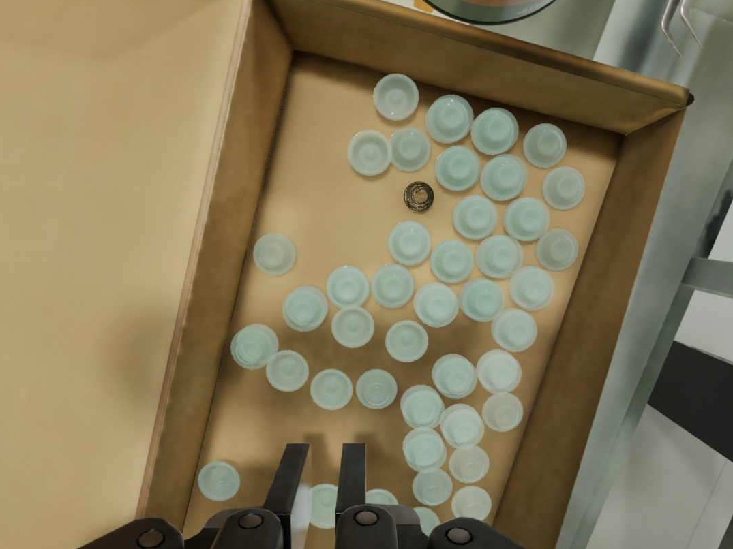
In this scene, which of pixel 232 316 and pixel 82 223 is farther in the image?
pixel 232 316

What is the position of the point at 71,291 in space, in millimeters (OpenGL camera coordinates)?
(-72, -4, -132)

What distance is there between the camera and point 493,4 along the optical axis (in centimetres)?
14.8

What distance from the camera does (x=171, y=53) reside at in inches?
4.96

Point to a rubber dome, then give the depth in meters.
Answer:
(310,316), 0.161 meters

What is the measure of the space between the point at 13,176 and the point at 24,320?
35mm

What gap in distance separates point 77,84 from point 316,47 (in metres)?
0.064

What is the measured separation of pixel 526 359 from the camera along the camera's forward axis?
0.173 meters

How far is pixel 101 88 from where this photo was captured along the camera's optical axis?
0.127 m

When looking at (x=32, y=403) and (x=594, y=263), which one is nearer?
(x=32, y=403)

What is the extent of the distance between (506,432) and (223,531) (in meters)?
0.104

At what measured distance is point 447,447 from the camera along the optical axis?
177mm

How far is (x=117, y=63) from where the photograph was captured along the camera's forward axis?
0.126m

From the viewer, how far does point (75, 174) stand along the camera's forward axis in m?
0.129

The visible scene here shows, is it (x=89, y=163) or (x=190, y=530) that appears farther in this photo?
(x=190, y=530)

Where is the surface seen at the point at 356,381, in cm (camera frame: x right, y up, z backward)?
(-0.3, -3.5, -17.5)

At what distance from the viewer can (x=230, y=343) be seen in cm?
17.4

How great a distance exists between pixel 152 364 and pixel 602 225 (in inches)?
5.25
